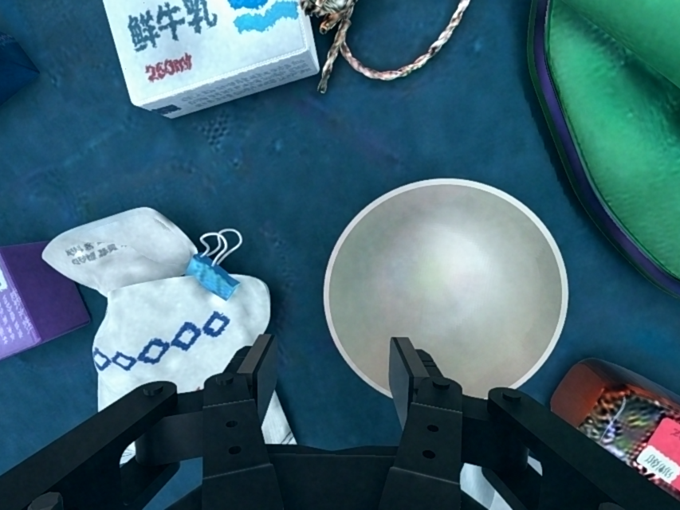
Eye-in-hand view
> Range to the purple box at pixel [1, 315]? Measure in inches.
Approximately 9.4 in.
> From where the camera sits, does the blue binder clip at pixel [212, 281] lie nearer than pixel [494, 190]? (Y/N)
N
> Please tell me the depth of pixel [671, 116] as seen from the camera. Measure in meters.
Roughly 0.203 m.
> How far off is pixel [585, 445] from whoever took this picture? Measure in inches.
3.4 in.
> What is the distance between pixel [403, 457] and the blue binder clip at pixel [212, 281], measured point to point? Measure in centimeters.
Somewhere around 17.7 cm.
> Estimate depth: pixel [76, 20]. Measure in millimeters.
254 mm or so.
